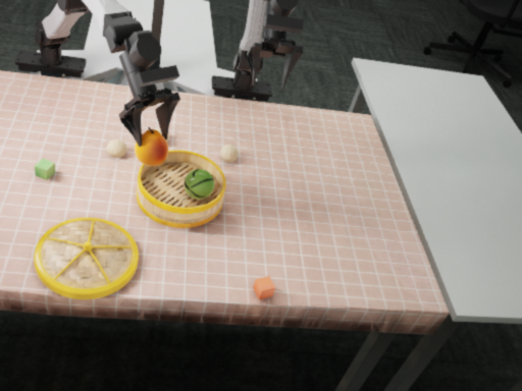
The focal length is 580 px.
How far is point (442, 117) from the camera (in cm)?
206.2
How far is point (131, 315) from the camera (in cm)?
126.9
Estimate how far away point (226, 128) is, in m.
1.73
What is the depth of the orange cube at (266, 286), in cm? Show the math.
True size ~ 4.8 cm
Opposite edges: (254, 290), (274, 285)
Size in pixels = sqrt((274 - 254)**2 + (290 - 285)**2) = 21 px
Distance from the camera = focal length * true size / size in pixels = 580 * 4.8 / 21 = 132.6 cm
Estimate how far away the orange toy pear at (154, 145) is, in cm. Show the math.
True size ~ 8.3 cm
Opposite edges: (140, 162), (163, 136)
Size in pixels = sqrt((163 - 140)**2 + (162 - 136)**2) = 35 px
Distance from the camera = focal length * true size / size in pixels = 580 * 8.3 / 35 = 137.5 cm
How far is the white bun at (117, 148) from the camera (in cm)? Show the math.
True size ~ 5.2 cm
Opposite edges: (107, 148), (127, 148)
Size in pixels = 127 - 107 = 20 px
Distance from the camera = focal length * true size / size in pixels = 580 * 5.2 / 20 = 150.8 cm
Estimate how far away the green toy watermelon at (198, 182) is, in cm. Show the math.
True size ~ 7.4 cm
Opposite edges: (198, 169), (198, 199)
Size in pixels = 199 - 169 = 30 px
Distance from the camera = focal length * true size / size in pixels = 580 * 7.4 / 30 = 143.1 cm
